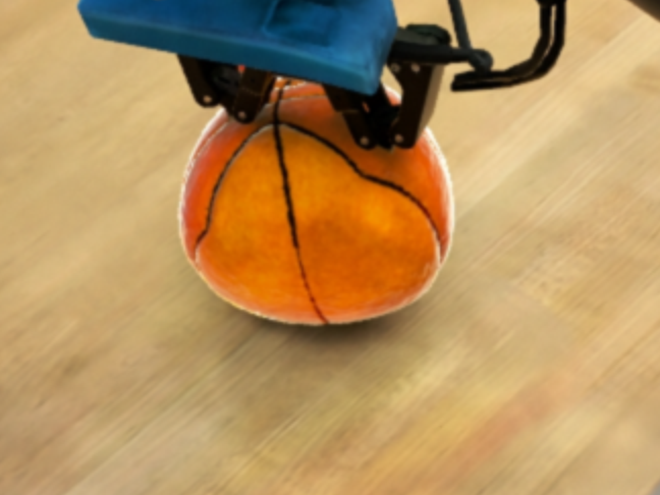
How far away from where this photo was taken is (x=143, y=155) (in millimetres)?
1263

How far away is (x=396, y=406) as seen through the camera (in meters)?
1.114

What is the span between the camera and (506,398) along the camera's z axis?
1113 mm

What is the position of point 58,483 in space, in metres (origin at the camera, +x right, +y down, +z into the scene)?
(-0.133, 0.116, 1.092)

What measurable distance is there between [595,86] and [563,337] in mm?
200

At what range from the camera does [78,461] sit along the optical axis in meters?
1.102

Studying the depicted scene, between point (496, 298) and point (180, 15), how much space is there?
0.300 metres

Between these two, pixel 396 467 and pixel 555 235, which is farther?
pixel 555 235

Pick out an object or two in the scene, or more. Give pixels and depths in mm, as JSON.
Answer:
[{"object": "plush basketball", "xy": [339, 210], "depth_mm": 1057}]

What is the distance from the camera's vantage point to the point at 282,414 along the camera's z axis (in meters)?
1.115

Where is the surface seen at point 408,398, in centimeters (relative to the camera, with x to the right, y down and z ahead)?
(3.9, 7.6, 111.7)

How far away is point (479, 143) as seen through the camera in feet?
4.105

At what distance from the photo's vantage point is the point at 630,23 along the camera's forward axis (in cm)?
131.9

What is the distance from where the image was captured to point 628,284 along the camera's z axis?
1.164m

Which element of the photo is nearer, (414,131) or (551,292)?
(414,131)

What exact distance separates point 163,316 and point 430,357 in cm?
14.4

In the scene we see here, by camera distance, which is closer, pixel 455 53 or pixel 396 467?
pixel 455 53

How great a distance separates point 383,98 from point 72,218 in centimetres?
23.8
